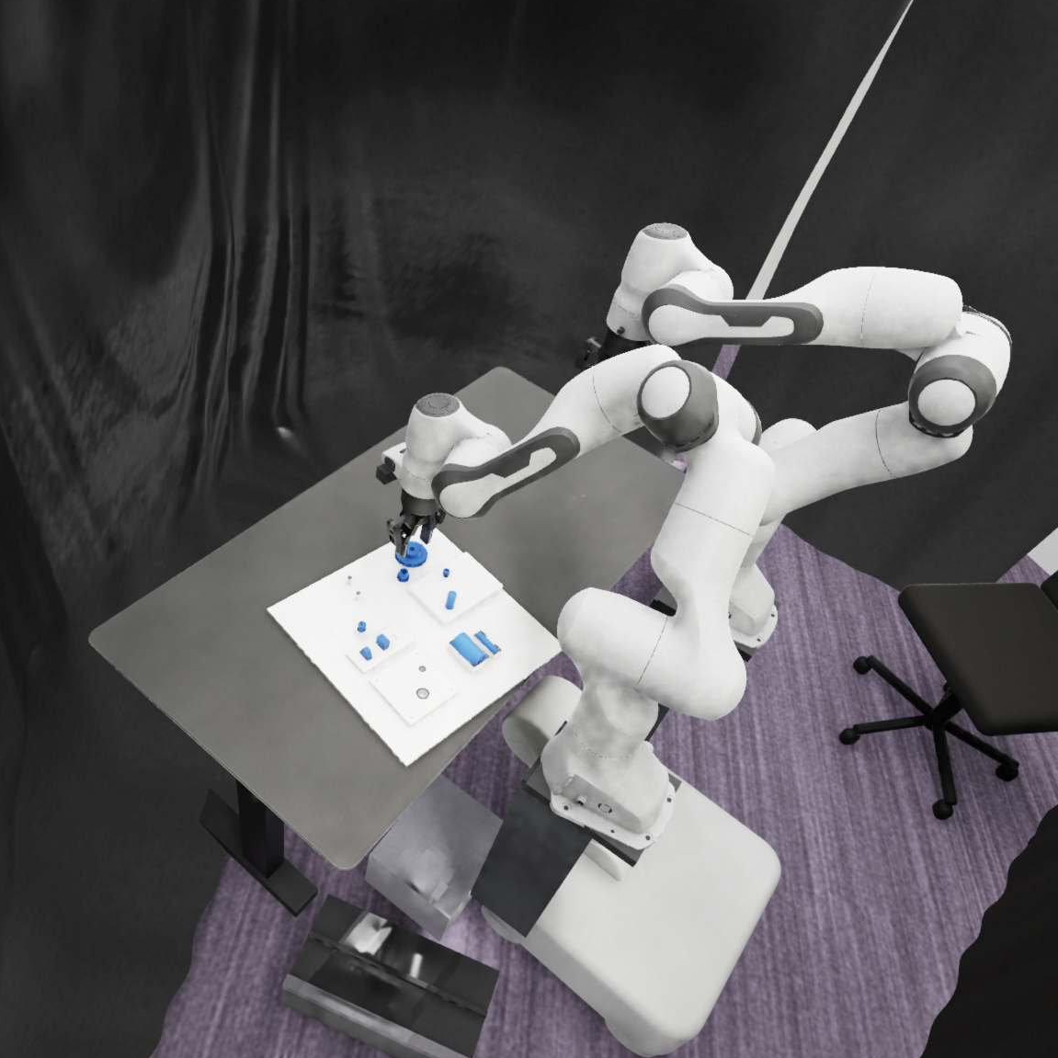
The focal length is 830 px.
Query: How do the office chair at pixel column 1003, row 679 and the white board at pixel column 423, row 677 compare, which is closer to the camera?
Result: white board
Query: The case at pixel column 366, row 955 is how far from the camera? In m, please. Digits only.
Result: 1.70
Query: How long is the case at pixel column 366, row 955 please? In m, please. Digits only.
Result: 0.40
